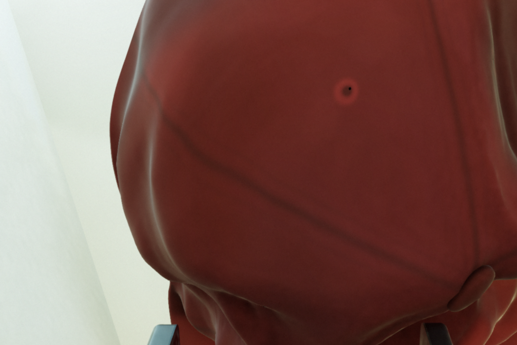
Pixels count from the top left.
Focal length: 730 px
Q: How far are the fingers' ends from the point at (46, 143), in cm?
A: ~27.6 cm
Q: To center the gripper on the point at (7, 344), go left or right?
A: Left
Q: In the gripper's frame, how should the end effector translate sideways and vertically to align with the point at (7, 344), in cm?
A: Left 13.5 cm, then down 6.0 cm
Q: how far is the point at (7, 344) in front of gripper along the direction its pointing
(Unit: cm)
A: ~10.6 cm
